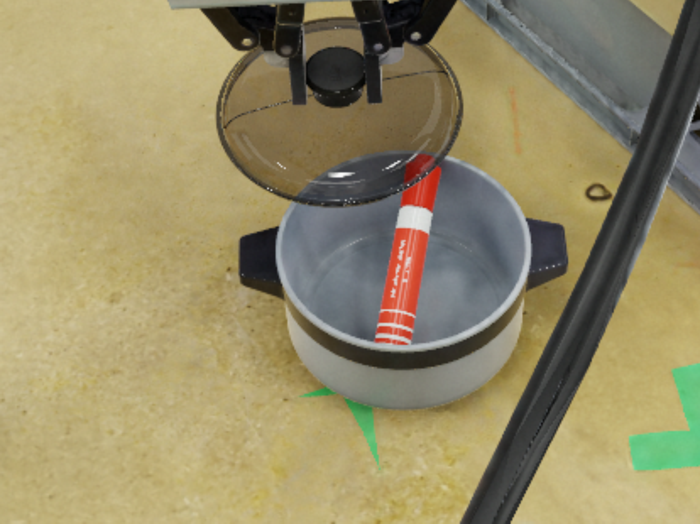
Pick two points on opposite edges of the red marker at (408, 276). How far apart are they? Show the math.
Real size ≈ 1.7 cm
Endpoints: (387, 272), (420, 279)
Size in the image = √((420 − 387)² + (279 − 272)²) = 34 px
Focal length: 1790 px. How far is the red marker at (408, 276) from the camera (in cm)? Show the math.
Depth = focal length × real size ÷ size in the image = 1790 × 1.7 ÷ 34 = 89.5 cm
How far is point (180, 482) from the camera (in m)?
0.86
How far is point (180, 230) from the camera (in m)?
0.96
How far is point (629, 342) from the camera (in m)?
0.91
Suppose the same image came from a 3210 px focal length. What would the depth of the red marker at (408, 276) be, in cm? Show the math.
Depth = focal length × real size ÷ size in the image = 3210 × 1.7 ÷ 34 = 160.5 cm
